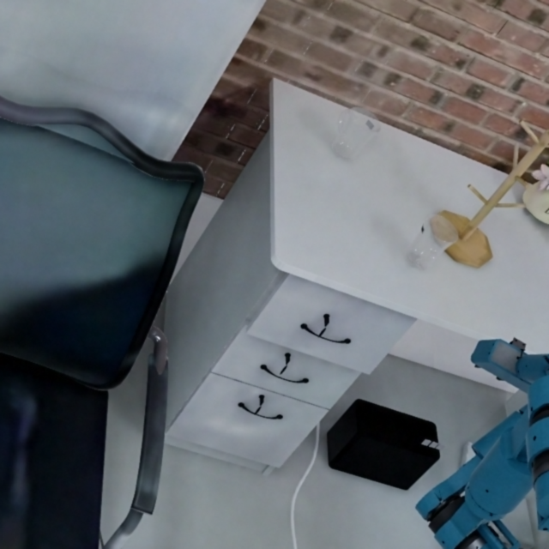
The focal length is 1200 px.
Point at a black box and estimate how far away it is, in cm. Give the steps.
Pixel: (397, 452)
Edge pixels: (330, 428), (435, 462)
Size in the image = sqrt((435 - 330)^2 + (462 - 428)^2) = 110 px
Physical size ≈ 28.6 cm
Distance from the camera = focal length * physical size / size in the image = 1200 * 28.6 / 110 = 312.0 cm
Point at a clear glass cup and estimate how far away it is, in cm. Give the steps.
Pixel: (350, 136)
Edge pixels: (333, 150), (370, 111)
Size in the image = sqrt((370 - 333)^2 + (150 - 111)^2) = 54 px
Physical size ≈ 11.9 cm
Distance from the camera = focal length * physical size / size in the image = 1200 * 11.9 / 54 = 264.4 cm
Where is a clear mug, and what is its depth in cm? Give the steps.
Pixel: (437, 227)
Edge pixels: (408, 261), (449, 221)
Size in the image = sqrt((449 - 408)^2 + (261 - 221)^2) = 57 px
Physical size ≈ 12.2 cm
Distance from the camera = focal length * physical size / size in the image = 1200 * 12.2 / 57 = 256.8 cm
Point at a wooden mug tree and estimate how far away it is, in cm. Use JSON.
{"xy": [471, 251], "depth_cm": 268.8}
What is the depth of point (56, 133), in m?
2.00
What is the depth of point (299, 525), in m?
2.94
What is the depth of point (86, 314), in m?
2.14
